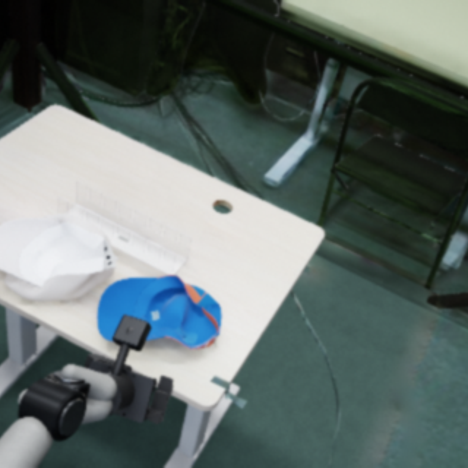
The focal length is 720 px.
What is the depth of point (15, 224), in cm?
149.1
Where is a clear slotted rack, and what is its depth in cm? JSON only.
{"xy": [167, 253], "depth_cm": 150.1}
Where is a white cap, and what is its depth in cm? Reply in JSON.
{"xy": [50, 256], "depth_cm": 150.3}
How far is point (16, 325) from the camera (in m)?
1.96
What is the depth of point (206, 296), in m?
1.51
